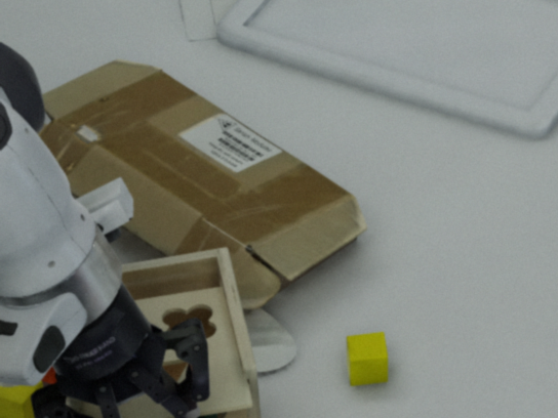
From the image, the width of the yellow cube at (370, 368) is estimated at three centimetres.
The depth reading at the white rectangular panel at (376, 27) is three hundred fourteen centimetres.
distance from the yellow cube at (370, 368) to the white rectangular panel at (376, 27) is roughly forty-five centimetres
